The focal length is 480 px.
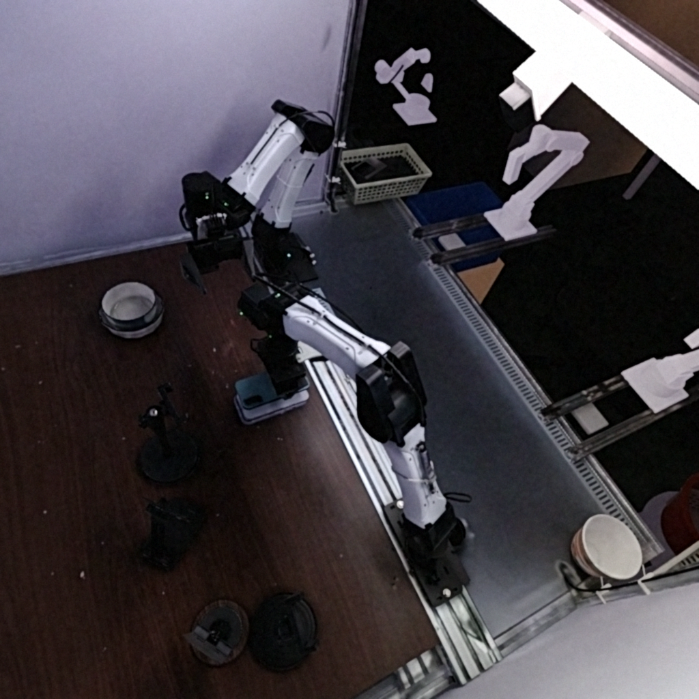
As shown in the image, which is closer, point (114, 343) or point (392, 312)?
point (114, 343)

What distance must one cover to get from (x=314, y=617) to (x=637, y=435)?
1.843 m

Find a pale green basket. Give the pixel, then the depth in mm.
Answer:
(390,149), 1553 mm

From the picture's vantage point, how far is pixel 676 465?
204.2 centimetres

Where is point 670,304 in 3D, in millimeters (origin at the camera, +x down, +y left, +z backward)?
(-177, -1269, -1878)

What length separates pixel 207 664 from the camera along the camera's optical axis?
775mm

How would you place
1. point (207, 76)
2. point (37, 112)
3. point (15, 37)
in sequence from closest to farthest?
point (15, 37)
point (37, 112)
point (207, 76)

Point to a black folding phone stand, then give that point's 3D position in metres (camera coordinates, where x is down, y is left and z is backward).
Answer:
[174,525], at (0.325, 0.323, -0.876)

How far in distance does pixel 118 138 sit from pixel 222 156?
0.802ft

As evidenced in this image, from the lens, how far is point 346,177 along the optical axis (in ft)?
4.789

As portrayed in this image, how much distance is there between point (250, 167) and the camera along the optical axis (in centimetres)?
97.7

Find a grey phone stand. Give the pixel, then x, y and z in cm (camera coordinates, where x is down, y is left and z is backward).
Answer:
(228, 625), at (46.4, 20.4, -79.9)

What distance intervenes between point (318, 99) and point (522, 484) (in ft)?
3.443

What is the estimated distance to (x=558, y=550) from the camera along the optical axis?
0.973 meters

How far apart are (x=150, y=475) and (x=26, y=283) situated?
0.597 meters

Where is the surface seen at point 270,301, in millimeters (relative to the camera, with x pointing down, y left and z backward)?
(-78, 127, -767)

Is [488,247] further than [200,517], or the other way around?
[488,247]

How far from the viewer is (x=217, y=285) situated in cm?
122.0

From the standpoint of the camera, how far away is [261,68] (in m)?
1.081

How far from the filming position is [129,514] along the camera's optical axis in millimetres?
882
